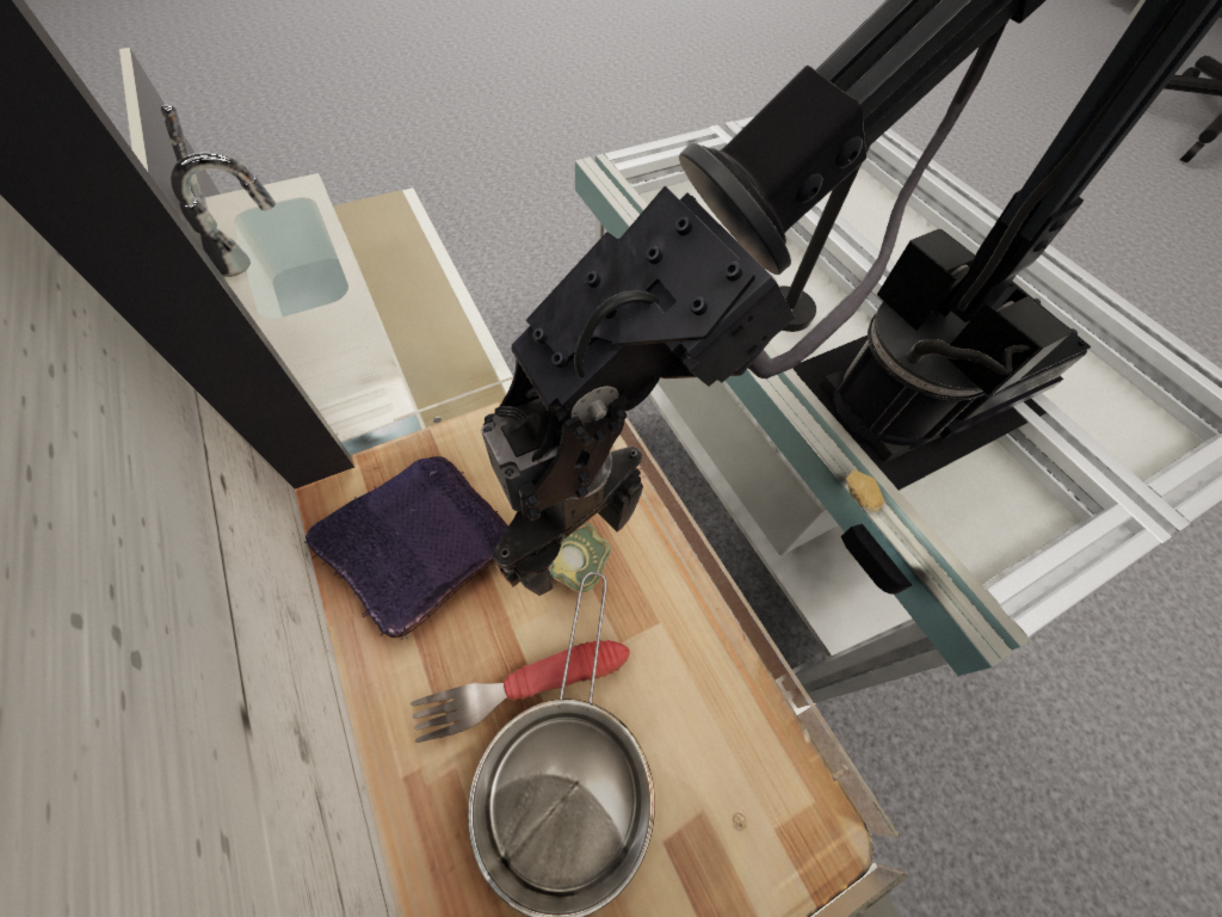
I'm about to grab the dark purple cloth at pixel column 383, row 557. How wide is it?
(A) 0.10 m
(B) 0.15 m
(A) 0.10 m
Report the point-to-point distance between the dark purple cloth at pixel column 383, row 557 and the flat beige panel at pixel column 489, row 345.
(A) 0.16 m
(B) 0.29 m
(B) 0.29 m
For this image, determine the depth of the metal pan at pixel column 534, row 818.
(A) 0.29 m
(B) 0.47 m
(A) 0.29 m
